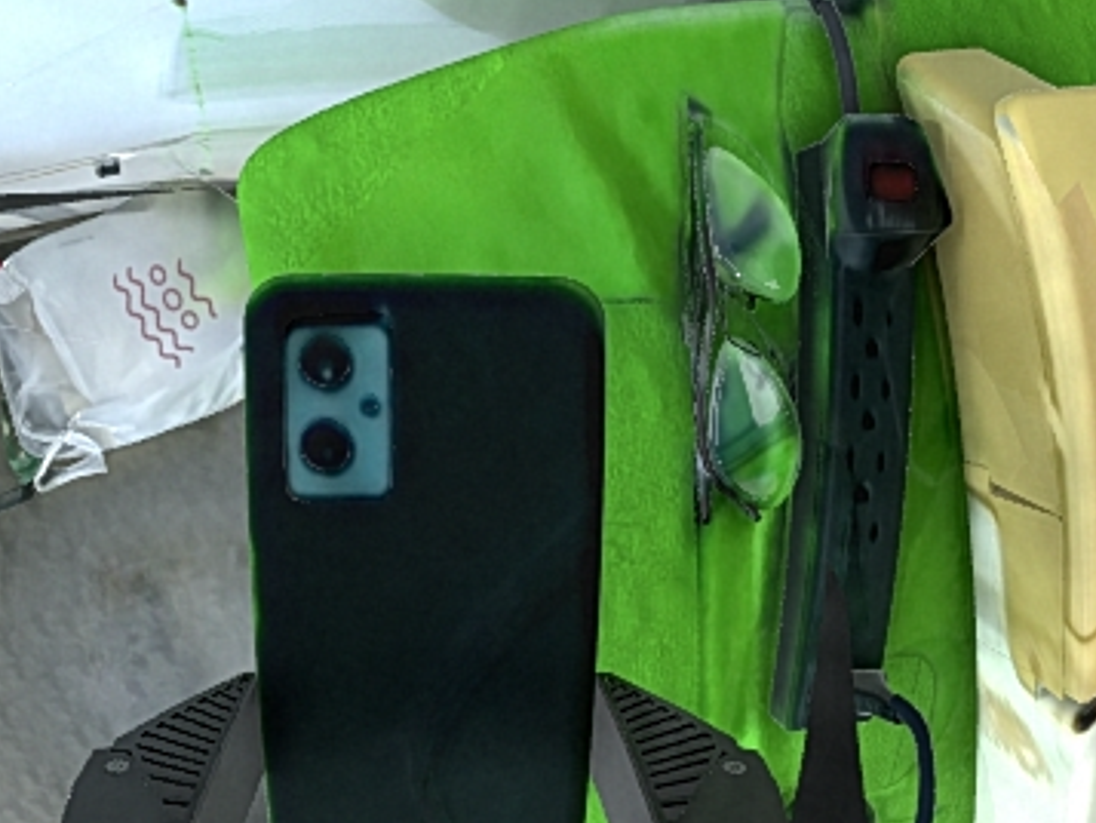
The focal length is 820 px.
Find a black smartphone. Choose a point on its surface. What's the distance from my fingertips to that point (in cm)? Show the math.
Where the fingertips would meet: at (426, 698), depth ≈ 21.5 cm
Black smartphone: at (486, 624), depth ≈ 19.4 cm
Forward = object depth − fingertip depth = 19.4 − 21.5 = -2.1 cm
Right of the fingertips ≈ 1.5 cm
Down from the fingertips ≈ -2.5 cm
Total distance = √(forward² + right² + down²) = √((-2.1)² + 1.5² + (-2.5)²) = 3.6 cm
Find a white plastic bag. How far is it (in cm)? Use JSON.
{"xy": [62, 327], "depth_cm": 86.1}
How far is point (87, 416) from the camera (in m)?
0.896
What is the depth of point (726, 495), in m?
0.298
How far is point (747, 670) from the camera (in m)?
0.308
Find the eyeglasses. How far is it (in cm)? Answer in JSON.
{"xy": [759, 406], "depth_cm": 28.0}
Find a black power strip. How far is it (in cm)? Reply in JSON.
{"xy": [867, 173], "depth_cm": 24.8}
